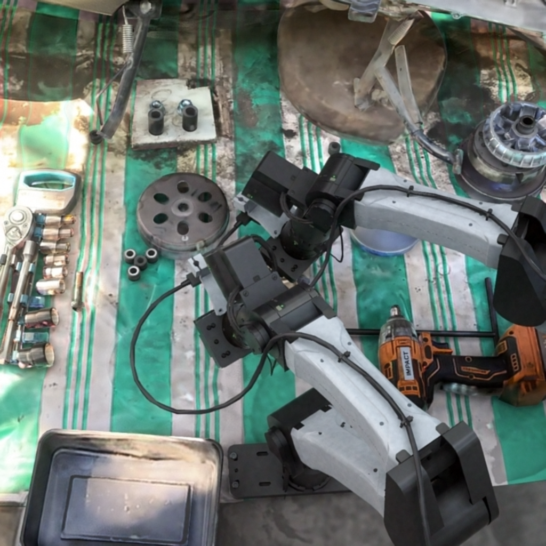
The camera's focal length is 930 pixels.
Input: Along the viewing direction, how far away is the dark grey hollow cylinder at [158, 129]?
Output: 1.45 m
Input: From this vantage point, how far off is the grey clutch bell at [180, 211]?
Output: 1.36 m
Input: Is it more than 0.6 m from the camera to the point at [367, 85]?
Output: yep
Input: i need the depth for the point at [477, 12]
Output: 1.30 m
Input: does the point at [217, 248] sit closer to the lens than the point at [287, 49] does
Output: yep
Input: When you look at this picture and think about how far things are from the camera, which would you say is nearer, the point at [498, 131] or the point at [517, 275]?
Output: the point at [517, 275]
Input: How far away from the viewer does the point at [75, 519] sit?
Output: 1.14 m
